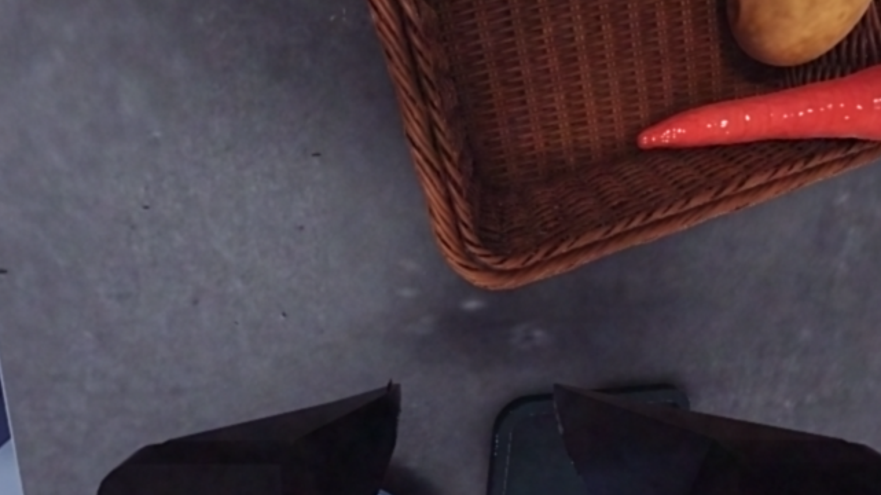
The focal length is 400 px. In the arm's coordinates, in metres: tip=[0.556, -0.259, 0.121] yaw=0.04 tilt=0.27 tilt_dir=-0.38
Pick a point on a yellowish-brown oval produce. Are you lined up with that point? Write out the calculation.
Yellowish-brown oval produce: pixel (797, 2)
Where the gripper would land: (420, 284)
Error right in the image ~ 0.178 m
Error up in the image ~ 0.153 m
Image right, in the arm's axes = (cos(yaw), sin(yaw)) = (cos(0.04), sin(0.04)) = (0.999, 0.040)
Image up, in the arm's axes = (-sin(yaw), cos(yaw)) = (-0.040, 0.999)
Move = error right * image right + error up * image up = 0.178 * (0.999, 0.040) + 0.153 * (-0.040, 0.999) = (0.172, 0.160) m
New position = tip + move = (0.556, -0.259) + (0.172, 0.160) = (0.728, -0.099) m
Distance to move = sqrt(0.172**2 + 0.160**2) = 0.235 m
Lined up (within 0.02 m)? 0.235 >= 0.02, so no
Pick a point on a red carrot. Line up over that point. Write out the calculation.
Red carrot: pixel (876, 98)
Where the gripper would land: (420, 284)
Error right in the image ~ 0.225 m
Error up in the image ~ 0.107 m
Image right, in the arm's axes = (cos(yaw), sin(yaw)) = (cos(0.04), sin(0.04)) = (0.999, 0.040)
Image up, in the arm's axes = (-sin(yaw), cos(yaw)) = (-0.040, 0.999)
Move = error right * image right + error up * image up = 0.225 * (0.999, 0.040) + 0.107 * (-0.040, 0.999) = (0.220, 0.116) m
New position = tip + move = (0.556, -0.259) + (0.220, 0.116) = (0.776, -0.143) m
Distance to move = sqrt(0.220**2 + 0.116**2) = 0.249 m
Lined up before the move (within 0.02 m)? 0.249 >= 0.02, so no
